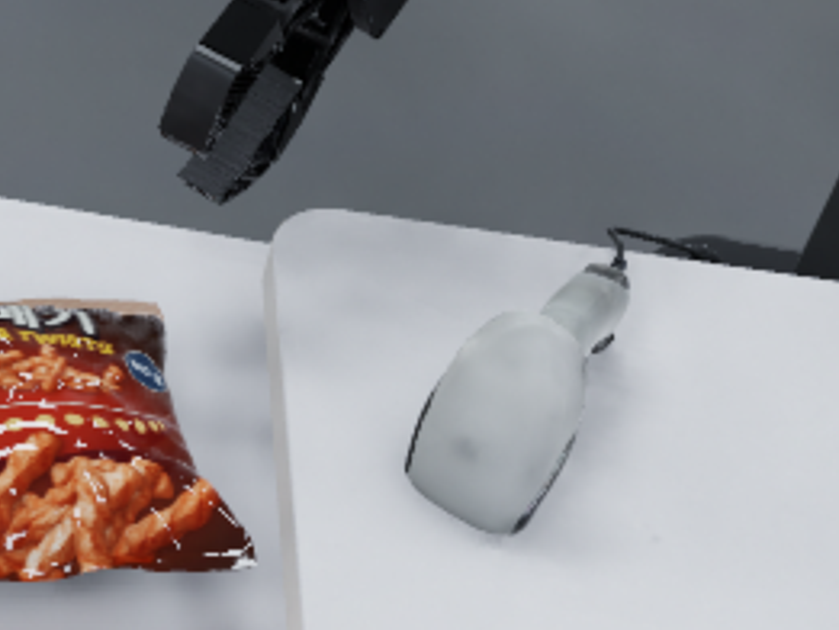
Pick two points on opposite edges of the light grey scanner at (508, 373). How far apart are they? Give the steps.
Real size ~ 6.2 cm
Opposite edges: (460, 349), (581, 409)
Size in pixels = sqrt((581 - 460)**2 + (409 - 349)**2) = 135 px
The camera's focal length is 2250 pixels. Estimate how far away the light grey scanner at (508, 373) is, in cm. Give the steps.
Depth = focal length * real size / size in pixels = 2250 * 6.2 / 135 = 103.3 cm
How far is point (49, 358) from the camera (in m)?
1.027
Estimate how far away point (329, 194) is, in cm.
250.1
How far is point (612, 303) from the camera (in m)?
1.110
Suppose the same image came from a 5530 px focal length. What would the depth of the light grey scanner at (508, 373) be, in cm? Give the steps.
Depth = focal length * real size / size in pixels = 5530 * 6.2 / 135 = 254.0 cm
